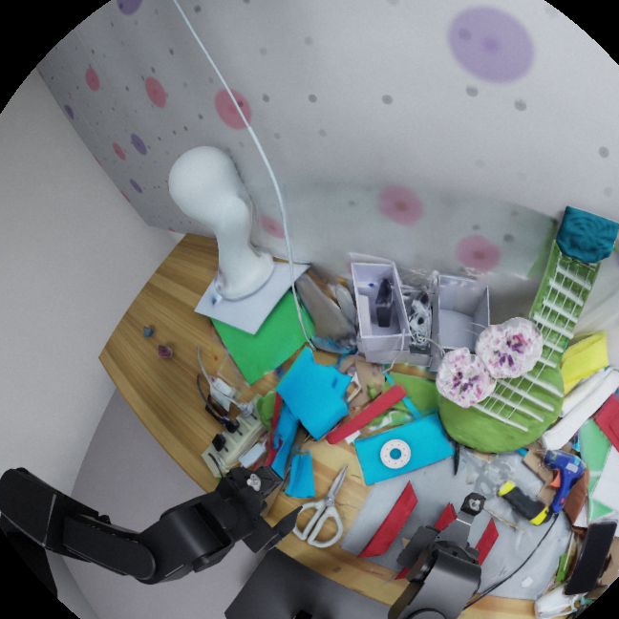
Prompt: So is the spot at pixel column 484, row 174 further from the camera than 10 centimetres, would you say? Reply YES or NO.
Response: YES

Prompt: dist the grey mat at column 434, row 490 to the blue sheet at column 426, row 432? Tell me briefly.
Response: Close to 11.1 centimetres.

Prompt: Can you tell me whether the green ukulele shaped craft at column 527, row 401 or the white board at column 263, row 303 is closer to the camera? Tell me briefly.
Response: the green ukulele shaped craft

